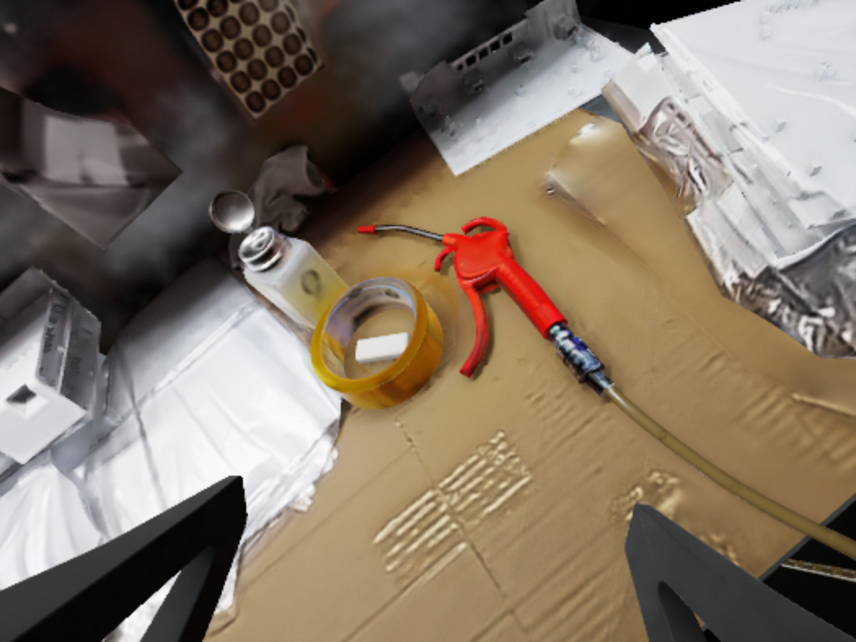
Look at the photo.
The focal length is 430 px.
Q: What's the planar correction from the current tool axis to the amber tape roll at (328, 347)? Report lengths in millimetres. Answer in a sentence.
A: In the gripper's frame, pointing the fingers straight at the amber tape roll at (328, 347) calls for a shift of 98 mm to the left and 81 mm down.
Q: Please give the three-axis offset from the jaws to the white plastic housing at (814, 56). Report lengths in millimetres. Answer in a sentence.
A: I can touch the white plastic housing at (814, 56) with my fingertips by moving 249 mm to the right, 140 mm up and 268 mm forward.
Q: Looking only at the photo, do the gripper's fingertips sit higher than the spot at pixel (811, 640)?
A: Yes.
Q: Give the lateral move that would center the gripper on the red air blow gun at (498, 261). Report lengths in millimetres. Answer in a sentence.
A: Laterally, the red air blow gun at (498, 261) lies away from the gripper tips by 44 mm to the right.
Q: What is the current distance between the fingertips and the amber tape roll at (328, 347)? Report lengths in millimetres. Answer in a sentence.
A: The distance from the fingertips to the amber tape roll is 283 mm.
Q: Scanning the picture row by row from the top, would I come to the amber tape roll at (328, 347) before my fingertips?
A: Yes.
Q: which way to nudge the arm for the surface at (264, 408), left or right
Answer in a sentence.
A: From the hand's current position, the surface at (264, 408) is to the left.
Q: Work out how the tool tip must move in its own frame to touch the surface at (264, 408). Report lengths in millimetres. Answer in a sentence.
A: The TCP reaches the surface at (264, 408) after a tool-frame translation of 150 mm to the left, 128 mm down and 230 mm forward.
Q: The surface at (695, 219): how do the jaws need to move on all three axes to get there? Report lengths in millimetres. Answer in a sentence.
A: For the tool tip to get to the surface at (695, 219), move it 173 mm to the right, 35 mm up and 232 mm forward.
